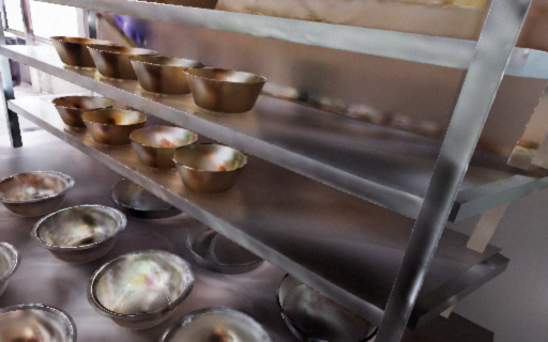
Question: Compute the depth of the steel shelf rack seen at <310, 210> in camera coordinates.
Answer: 0.610 m.

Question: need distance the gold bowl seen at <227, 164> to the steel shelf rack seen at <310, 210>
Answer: 0.202 m.

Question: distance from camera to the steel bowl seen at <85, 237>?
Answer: 0.689 m.

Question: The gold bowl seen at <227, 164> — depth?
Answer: 0.694 m.

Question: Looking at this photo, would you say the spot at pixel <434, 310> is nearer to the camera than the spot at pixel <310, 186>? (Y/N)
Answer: Y.

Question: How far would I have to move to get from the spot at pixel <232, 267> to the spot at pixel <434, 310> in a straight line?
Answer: 0.346 m.

